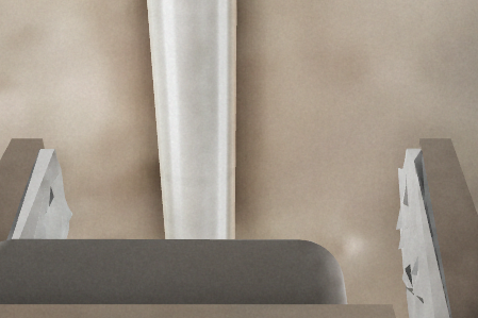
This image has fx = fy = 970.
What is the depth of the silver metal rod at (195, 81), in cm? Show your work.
Real size ≈ 1.2 cm
Endpoints: (153, 81), (236, 81)
Size in pixels = 236 − 153 = 83 px
Depth = focal length × real size / size in pixels = 970 × 1.2 / 83 = 14.0 cm
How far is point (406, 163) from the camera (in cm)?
13.6
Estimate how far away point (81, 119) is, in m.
0.15
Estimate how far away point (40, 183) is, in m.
0.13
